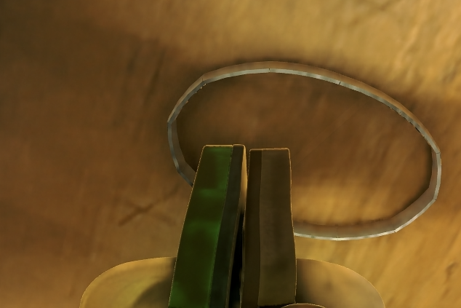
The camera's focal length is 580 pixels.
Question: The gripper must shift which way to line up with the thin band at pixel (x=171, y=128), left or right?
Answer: left

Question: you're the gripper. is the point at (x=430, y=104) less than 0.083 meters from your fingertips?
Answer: yes

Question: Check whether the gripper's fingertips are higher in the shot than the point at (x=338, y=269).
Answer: yes

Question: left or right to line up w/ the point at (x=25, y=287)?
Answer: left

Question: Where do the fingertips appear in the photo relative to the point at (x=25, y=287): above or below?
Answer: above

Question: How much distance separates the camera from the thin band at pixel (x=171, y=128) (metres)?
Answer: roughly 0.11 meters

